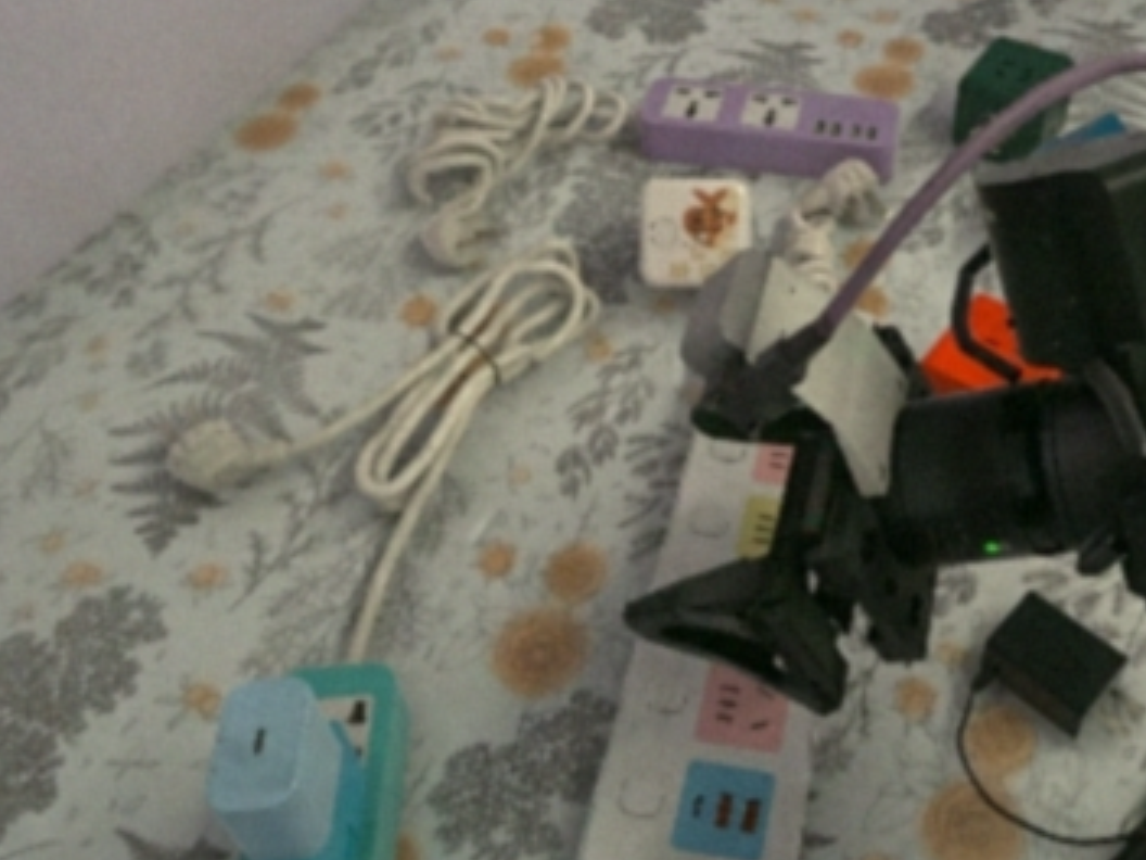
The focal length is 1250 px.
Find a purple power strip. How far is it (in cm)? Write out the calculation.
Pixel: (750, 122)
Edge pixels: (625, 116), (897, 143)
Apparent span = sqrt((897 - 625)^2 + (143 - 116)^2) = 273 px
Real span: about 17.4 cm
Distance = focal length * real span / apparent span = 1250 * 17.4 / 273 = 79.7 cm
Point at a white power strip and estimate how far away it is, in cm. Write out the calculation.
Pixel: (698, 754)
Edge pixels: (599, 782), (800, 836)
Apparent span = sqrt((800 - 599)^2 + (836 - 782)^2) = 208 px
Real span: about 7.8 cm
Distance = focal length * real span / apparent span = 1250 * 7.8 / 208 = 46.9 cm
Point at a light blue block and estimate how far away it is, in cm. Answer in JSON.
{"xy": [255, 757], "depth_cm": 37.9}
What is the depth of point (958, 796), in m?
0.50
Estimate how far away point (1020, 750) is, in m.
0.51
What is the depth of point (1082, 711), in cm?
49.8
